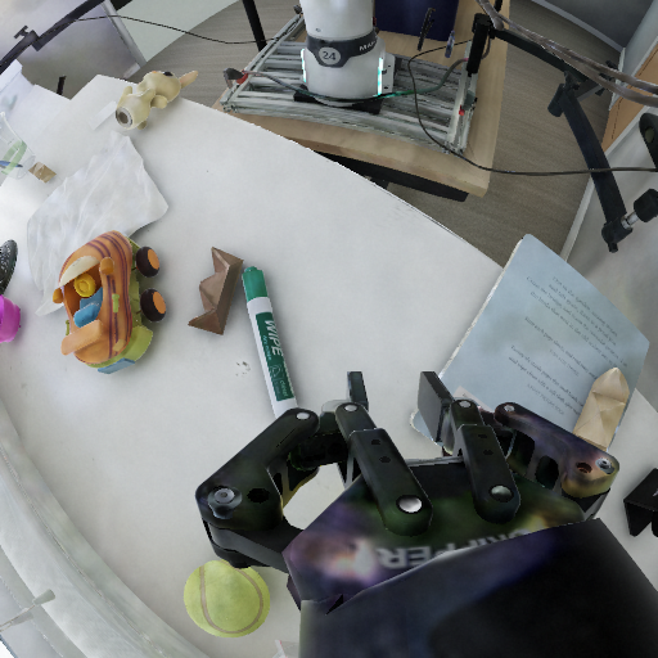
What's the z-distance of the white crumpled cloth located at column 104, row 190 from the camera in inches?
11.5 inches.

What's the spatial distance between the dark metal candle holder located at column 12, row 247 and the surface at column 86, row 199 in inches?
6.7 inches.

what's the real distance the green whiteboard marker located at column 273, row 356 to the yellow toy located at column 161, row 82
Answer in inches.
14.4 inches.

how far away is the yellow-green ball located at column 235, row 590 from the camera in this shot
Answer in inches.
6.4 inches.

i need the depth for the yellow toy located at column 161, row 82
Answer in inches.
11.4 inches.

